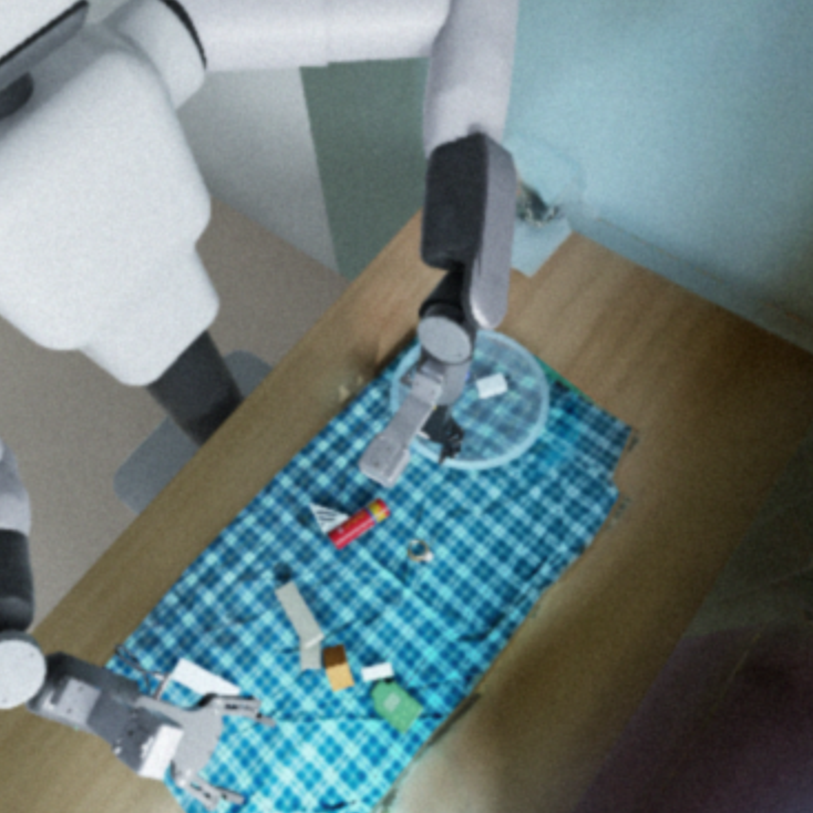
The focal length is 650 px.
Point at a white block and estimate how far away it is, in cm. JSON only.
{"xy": [191, 674], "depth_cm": 85.0}
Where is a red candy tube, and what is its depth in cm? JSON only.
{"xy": [379, 512], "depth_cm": 89.3}
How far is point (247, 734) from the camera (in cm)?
82.6
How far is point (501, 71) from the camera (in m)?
0.642
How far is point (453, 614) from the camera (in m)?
0.858
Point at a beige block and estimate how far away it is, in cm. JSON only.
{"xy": [293, 601], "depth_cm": 86.7}
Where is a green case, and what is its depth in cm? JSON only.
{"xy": [404, 716], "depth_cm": 80.3}
